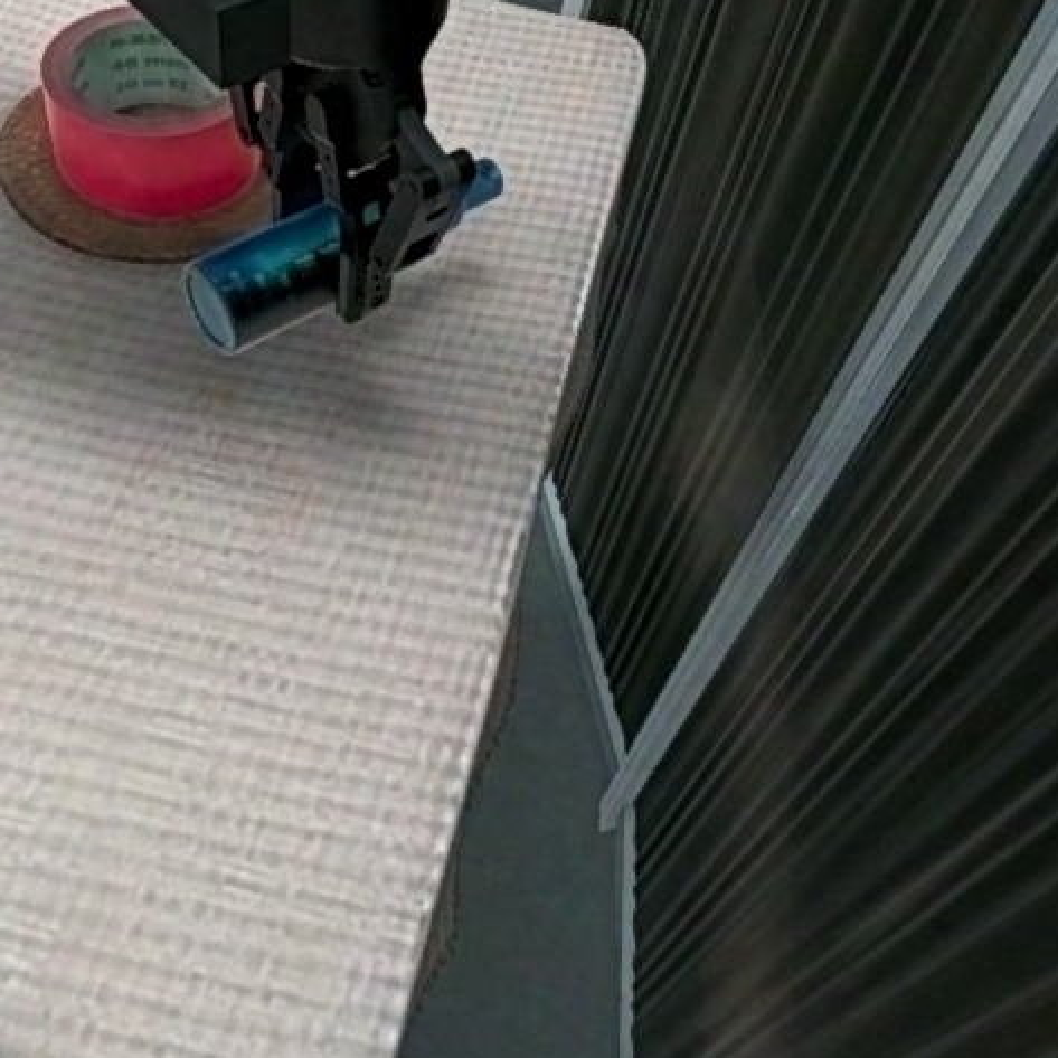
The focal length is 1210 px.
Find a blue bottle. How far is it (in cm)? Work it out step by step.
Position in the image: (300, 287)
Endpoints: (251, 235), (294, 324)
Size in the image = sqrt((294 - 251)^2 + (324 - 235)^2) = 99 px
True size ≈ 3.9 cm
Depth = focal length * true size / size in the image = 1210 * 3.9 / 99 = 47.7 cm
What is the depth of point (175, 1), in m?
0.35
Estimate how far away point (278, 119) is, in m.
0.46
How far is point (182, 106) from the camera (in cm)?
62.4
